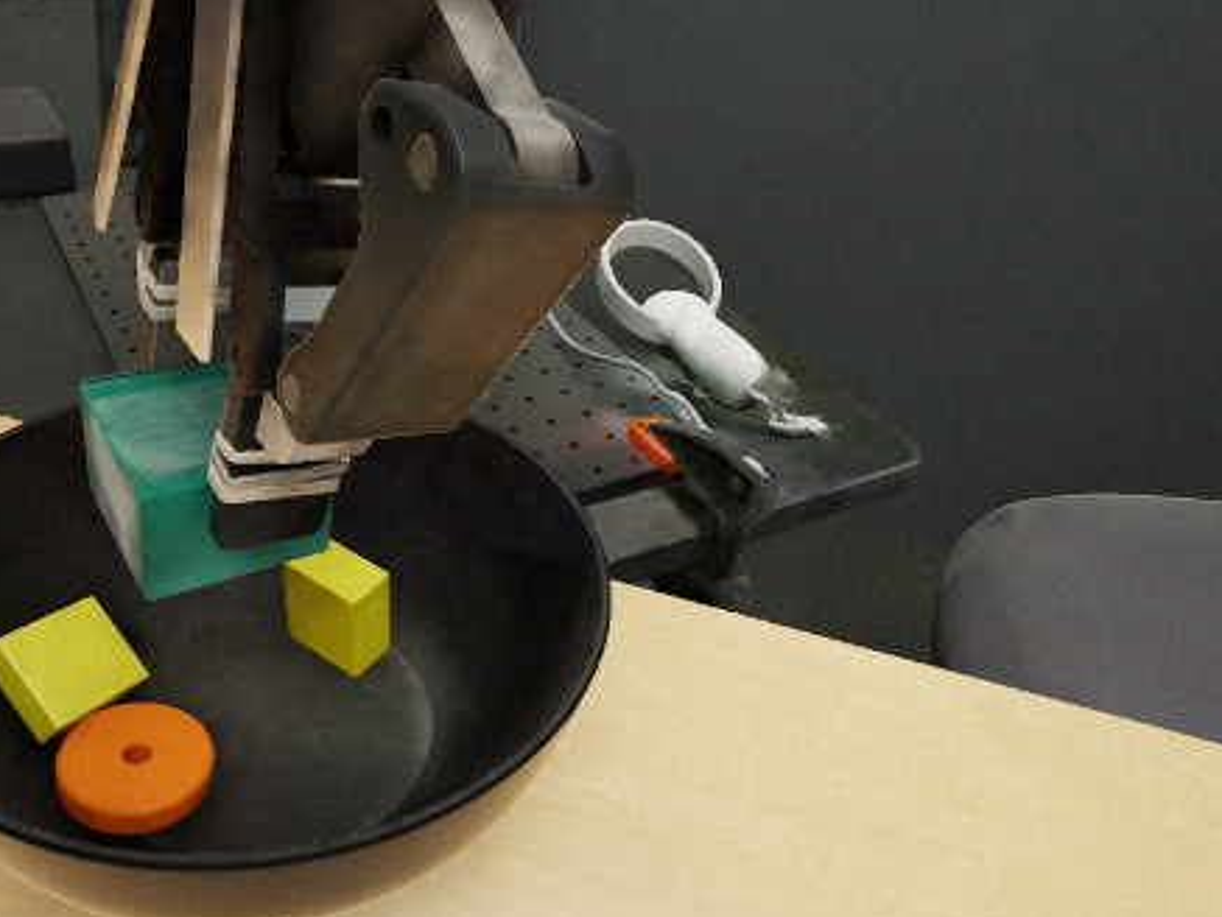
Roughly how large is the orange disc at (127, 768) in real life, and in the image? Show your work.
True span ~ 3.7 cm
Edges: (55, 768), (211, 768)
Apparent span = 211 - 55 = 156 px
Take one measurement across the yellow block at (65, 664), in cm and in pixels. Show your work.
True span ~ 3.3 cm
Edges: (10, 701), (117, 630)
Apparent span = sqrt((117 - 10)**2 + (701 - 630)**2) = 128 px
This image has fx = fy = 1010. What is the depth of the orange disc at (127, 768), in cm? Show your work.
Depth = focal length * true span / apparent span = 1010 * 3.7 / 156 = 24.0 cm
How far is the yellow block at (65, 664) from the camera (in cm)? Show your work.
Depth = focal length * true span / apparent span = 1010 * 3.3 / 128 = 26.0 cm
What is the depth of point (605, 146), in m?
0.122
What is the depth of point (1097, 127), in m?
1.613
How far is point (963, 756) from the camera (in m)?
0.307
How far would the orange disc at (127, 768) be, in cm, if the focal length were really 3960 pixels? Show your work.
Depth = focal length * true span / apparent span = 3960 * 3.7 / 156 = 93.9 cm
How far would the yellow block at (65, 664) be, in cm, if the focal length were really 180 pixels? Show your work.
Depth = focal length * true span / apparent span = 180 * 3.3 / 128 = 4.6 cm
